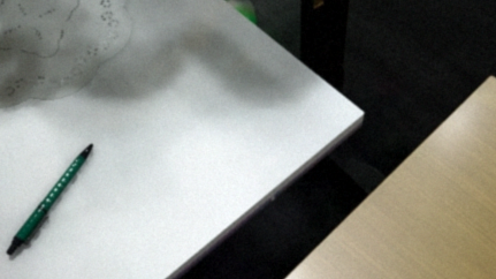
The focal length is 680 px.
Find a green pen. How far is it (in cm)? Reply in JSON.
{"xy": [18, 238], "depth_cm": 66.5}
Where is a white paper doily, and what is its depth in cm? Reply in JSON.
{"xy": [89, 15], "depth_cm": 81.7}
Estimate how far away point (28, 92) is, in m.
0.765
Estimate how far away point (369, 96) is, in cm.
162.1
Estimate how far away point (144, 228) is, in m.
0.678
